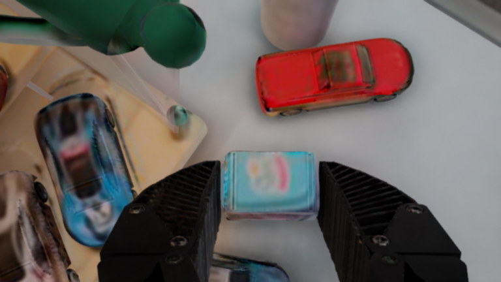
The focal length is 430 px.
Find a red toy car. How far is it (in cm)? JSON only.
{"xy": [344, 81], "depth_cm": 19.1}
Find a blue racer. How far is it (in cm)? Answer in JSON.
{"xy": [89, 154], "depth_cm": 17.3}
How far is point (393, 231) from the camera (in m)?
0.12
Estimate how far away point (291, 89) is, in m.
0.20
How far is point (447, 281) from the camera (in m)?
0.10
